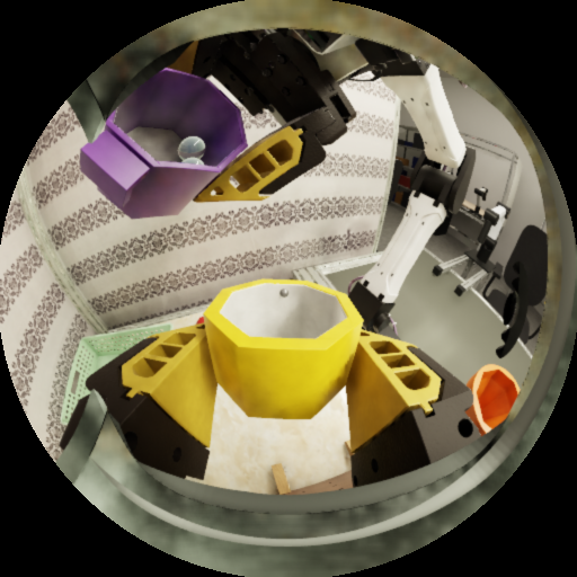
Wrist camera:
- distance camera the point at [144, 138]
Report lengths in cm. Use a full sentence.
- The camera's distance to the point at [144, 138] comes out to 6.7 cm.
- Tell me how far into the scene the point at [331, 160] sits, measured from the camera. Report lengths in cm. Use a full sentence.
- From the viewpoint of this photo, the point at [331, 160] is 46.0 cm away.
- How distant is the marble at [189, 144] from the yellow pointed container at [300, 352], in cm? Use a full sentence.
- The marble at [189, 144] lies at a distance from the yellow pointed container at [300, 352] of about 11.0 cm.
